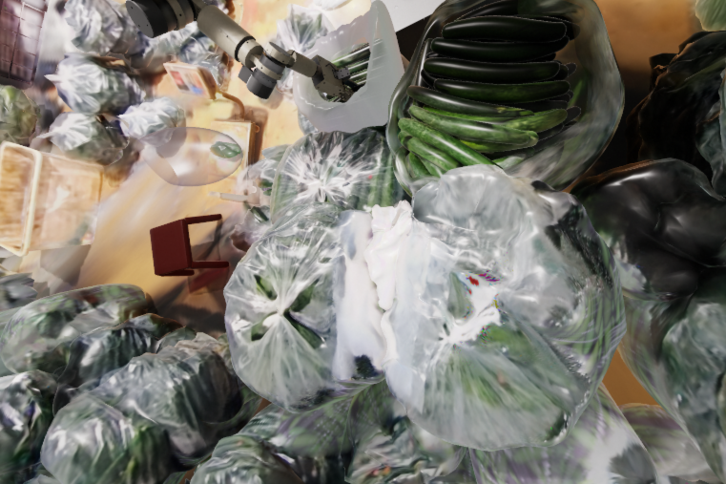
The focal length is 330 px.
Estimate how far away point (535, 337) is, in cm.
54.9
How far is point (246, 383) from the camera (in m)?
0.836
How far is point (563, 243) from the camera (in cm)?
53.1
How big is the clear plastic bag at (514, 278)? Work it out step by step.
Actual size ≈ 50.5 cm
Endpoints: (471, 447), (540, 180)
Size in the image = √((540 - 471)² + (447 - 180)²) = 276 px
